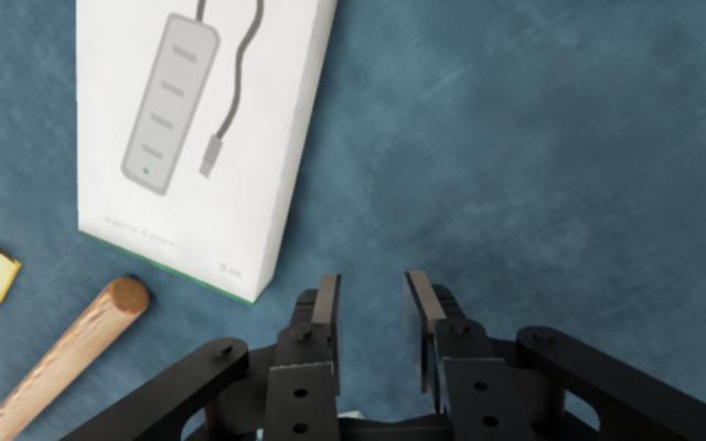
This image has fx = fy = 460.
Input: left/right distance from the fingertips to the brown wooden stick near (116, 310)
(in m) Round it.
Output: left 0.14 metres
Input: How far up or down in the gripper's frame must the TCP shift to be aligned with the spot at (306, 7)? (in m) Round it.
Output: up 0.10 metres
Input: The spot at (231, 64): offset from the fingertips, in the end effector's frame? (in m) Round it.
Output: left 0.06 metres, up 0.08 metres and forward 0.07 metres
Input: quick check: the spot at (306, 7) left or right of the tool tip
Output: left
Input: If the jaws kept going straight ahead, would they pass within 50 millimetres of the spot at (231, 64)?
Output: nope
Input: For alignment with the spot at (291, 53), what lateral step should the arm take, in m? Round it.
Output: left 0.03 metres
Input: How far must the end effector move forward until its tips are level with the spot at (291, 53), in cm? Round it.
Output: ~6 centimetres
